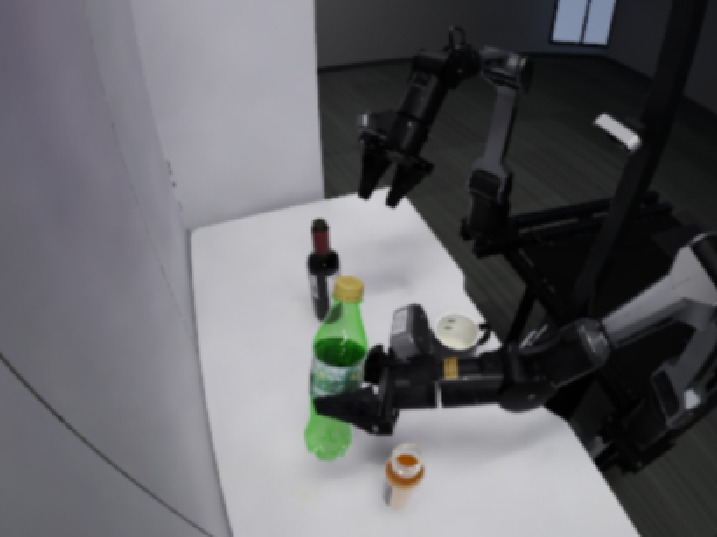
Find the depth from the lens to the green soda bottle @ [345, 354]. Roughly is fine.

Around 0.44 m.

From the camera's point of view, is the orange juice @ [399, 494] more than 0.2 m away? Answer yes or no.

Yes

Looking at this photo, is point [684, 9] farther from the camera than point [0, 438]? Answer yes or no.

Yes

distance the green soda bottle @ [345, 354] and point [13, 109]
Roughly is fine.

It comes to 0.38 m.

